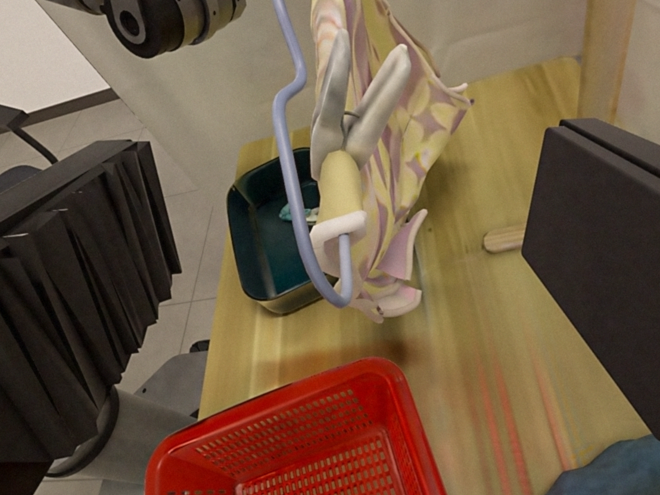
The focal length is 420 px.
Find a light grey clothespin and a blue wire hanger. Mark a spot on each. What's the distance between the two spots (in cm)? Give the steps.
Light grey clothespin: at (366, 120), depth ≈ 14.3 cm
Blue wire hanger: at (292, 178), depth ≈ 10.8 cm
Difference across the image ≈ 3.3 cm
Depth difference = 14.3 - 10.8 = 3.5 cm
Straight-line distance = √(difference across the image² + depth difference²) = √(3.3² + 3.5²) = 4.8 cm
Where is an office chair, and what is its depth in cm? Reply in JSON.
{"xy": [0, 112], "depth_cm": 137.1}
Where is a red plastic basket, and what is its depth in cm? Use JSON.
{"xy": [377, 389], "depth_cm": 41.1}
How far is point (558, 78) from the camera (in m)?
0.671
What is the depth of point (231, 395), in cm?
54.1
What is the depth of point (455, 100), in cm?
44.8
